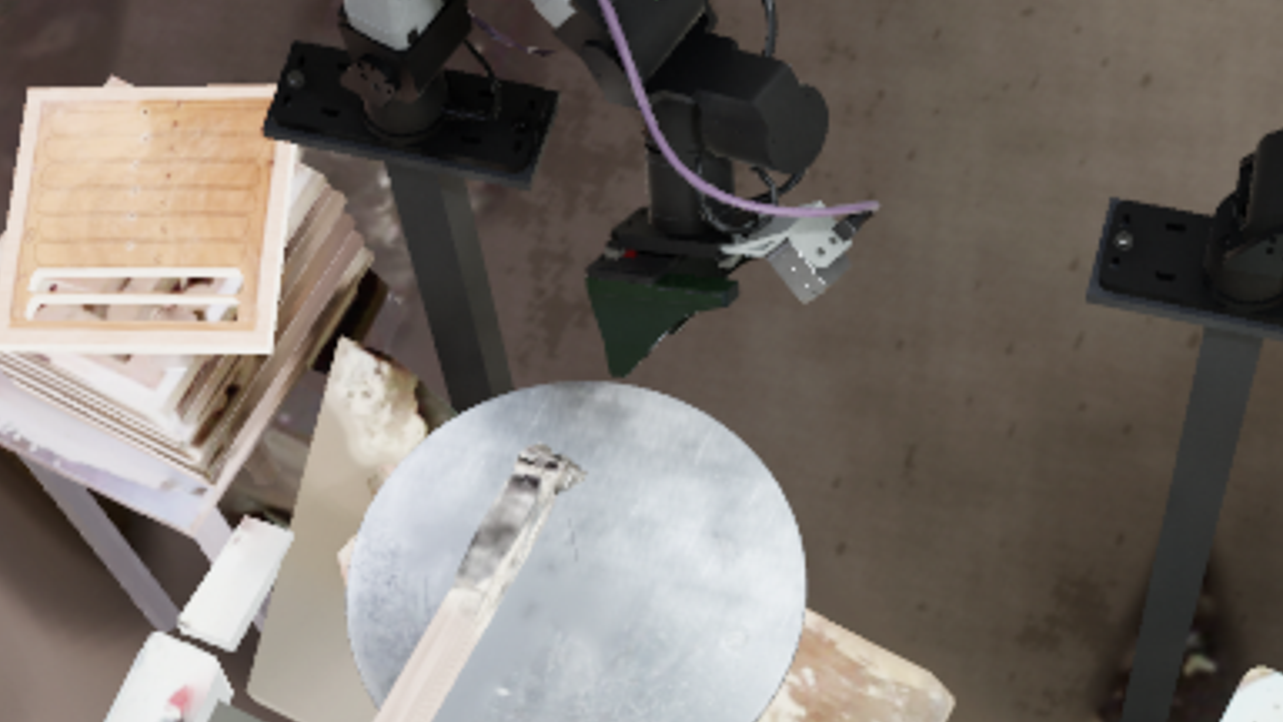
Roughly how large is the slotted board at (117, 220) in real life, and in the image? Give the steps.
True span ≈ 23.6 cm
Edges: (10, 220), (287, 220)
Span in the image = 287 - 10 = 277 px
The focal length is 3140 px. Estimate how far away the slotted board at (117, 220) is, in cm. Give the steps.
Distance = focal length × true span / span in the image = 3140 × 23.6 / 277 = 267.5 cm
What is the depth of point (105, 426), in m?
2.662
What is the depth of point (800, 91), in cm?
194.6
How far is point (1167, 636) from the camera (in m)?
2.748
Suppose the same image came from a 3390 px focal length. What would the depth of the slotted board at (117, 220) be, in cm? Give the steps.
Distance = focal length × true span / span in the image = 3390 × 23.6 / 277 = 288.8 cm
